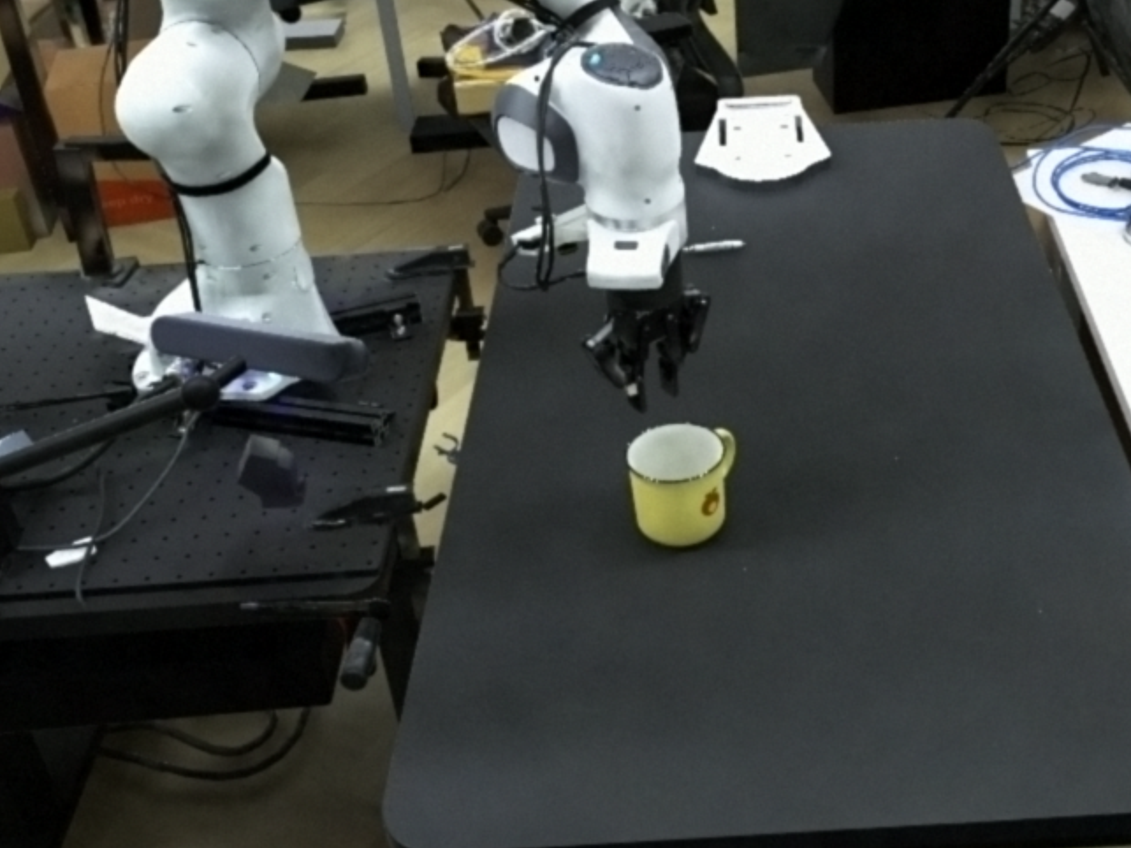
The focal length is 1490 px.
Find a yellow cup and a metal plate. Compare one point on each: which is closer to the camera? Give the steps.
Yellow cup: at (671, 453), depth: about 147.6 cm
Metal plate: at (767, 122), depth: about 221.1 cm
Compare the depths: 147.6 < 221.1
Closer to the camera: yellow cup
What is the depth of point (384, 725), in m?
2.26
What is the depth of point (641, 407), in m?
1.43
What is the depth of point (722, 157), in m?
2.12
